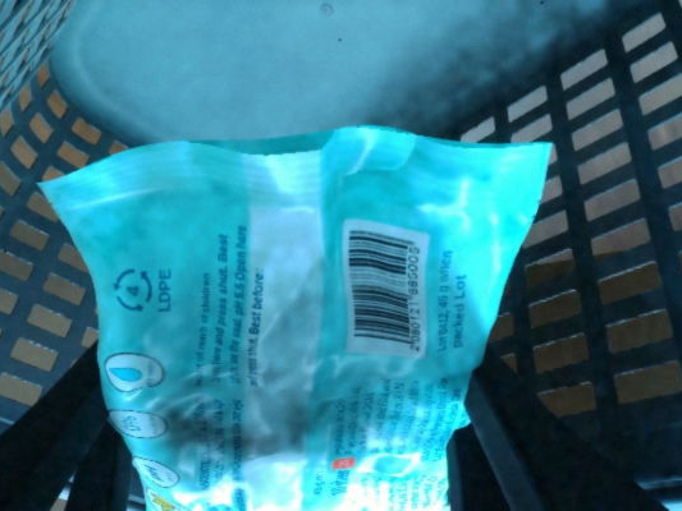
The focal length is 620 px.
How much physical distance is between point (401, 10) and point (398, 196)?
302 millimetres

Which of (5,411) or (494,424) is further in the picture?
(5,411)

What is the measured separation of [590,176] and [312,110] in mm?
223

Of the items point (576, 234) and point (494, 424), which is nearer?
point (494, 424)

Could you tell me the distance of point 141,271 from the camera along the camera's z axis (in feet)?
0.320

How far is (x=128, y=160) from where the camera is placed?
0.087 m

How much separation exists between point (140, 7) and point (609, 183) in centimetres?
28.9

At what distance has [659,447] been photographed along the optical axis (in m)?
0.241

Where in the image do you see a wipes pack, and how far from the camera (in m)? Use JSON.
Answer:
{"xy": [323, 274], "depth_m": 0.098}

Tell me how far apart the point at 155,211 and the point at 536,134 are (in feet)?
1.349

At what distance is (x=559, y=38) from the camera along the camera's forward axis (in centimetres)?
36.5

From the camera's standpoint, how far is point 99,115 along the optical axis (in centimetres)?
44.6

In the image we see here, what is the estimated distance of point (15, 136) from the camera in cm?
38.5

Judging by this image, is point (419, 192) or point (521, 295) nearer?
point (419, 192)

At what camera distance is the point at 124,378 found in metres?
0.106

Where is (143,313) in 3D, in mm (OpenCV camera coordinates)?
(-32, 9, 99)

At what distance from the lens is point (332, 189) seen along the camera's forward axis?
0.095 m

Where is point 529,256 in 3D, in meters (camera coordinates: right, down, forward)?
(0.097, 0.000, 0.325)
